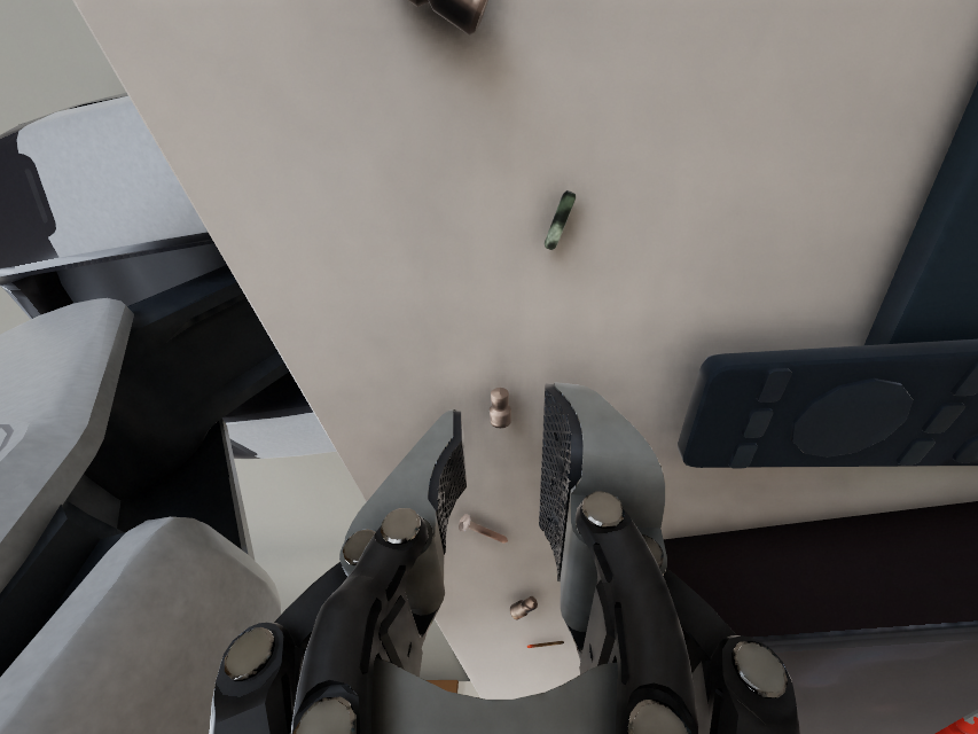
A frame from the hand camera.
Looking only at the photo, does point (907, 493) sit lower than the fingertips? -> yes
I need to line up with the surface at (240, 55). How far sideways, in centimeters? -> left: 5.9
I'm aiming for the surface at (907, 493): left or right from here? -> right
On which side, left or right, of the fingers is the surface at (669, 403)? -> right
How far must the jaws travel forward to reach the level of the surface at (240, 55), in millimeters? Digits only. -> 11
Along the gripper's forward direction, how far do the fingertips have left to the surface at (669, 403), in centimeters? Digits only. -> 1.0
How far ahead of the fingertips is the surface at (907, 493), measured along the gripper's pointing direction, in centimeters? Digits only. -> 0.9
